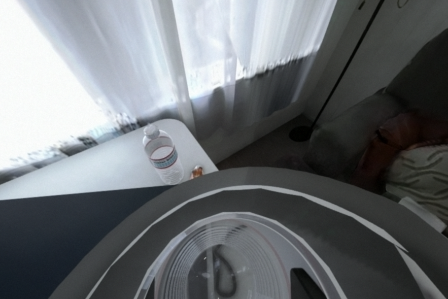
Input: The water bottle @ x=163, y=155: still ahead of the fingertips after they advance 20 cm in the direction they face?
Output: Yes
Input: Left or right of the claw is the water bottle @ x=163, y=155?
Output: The water bottle @ x=163, y=155? left.
